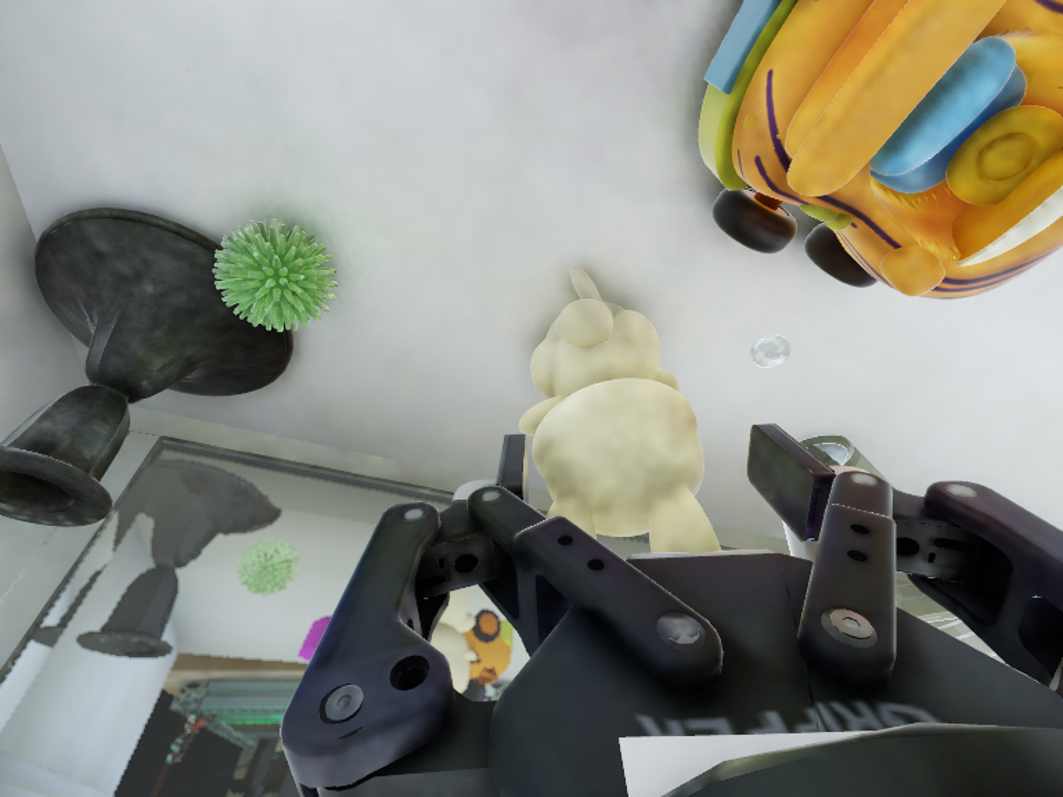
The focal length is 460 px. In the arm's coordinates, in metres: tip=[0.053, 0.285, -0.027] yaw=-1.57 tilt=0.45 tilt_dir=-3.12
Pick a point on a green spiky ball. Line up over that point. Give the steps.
Green spiky ball: pixel (271, 271)
Going straight down, the gripper lands at: (605, 331)
Offset right in the picture ~ -0.120 m
Offset up in the picture ~ 0.058 m
Picture right, in the arm's axes = (cos(yaw), sin(yaw)) = (cos(-1.57), sin(-1.57)) = (0.001, -1.000)
Picture up, in the arm's axes = (-sin(yaw), cos(yaw)) = (1.000, 0.001)
Move = offset right * picture right + offset up * picture up = -0.120 * (0.001, -1.000) + 0.058 * (1.000, 0.001) = (0.058, 0.120) m
New position = tip + move = (0.053, 0.285) + (0.058, 0.120) = (0.111, 0.405) m
Length of the move = sqrt(0.058**2 + 0.120**2) = 0.133 m
Lined up before the move (within 0.02 m)? 0.133 >= 0.02, so no
